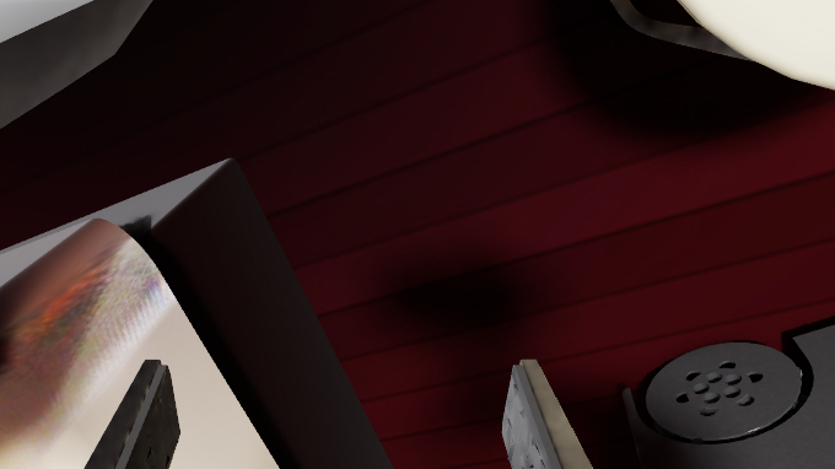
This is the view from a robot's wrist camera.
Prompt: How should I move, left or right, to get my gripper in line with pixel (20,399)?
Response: Left.

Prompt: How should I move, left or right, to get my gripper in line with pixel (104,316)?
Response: Left.

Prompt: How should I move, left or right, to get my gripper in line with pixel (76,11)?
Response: Left.

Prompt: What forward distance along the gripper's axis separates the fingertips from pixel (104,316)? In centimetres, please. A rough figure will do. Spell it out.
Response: Thirty-three centimetres.

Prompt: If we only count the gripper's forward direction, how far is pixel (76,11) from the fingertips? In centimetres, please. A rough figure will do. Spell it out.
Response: Thirteen centimetres.

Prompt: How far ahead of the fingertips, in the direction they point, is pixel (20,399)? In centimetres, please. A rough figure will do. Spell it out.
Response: Twenty-two centimetres.

